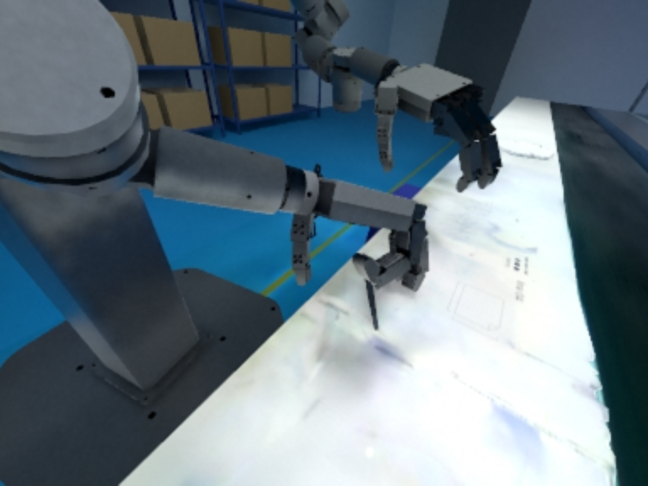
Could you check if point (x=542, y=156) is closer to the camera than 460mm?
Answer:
No
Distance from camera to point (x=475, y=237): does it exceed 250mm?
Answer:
Yes
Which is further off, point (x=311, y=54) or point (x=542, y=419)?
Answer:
Point (x=311, y=54)
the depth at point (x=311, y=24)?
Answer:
Roughly 672mm
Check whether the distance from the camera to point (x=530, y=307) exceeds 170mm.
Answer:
Yes
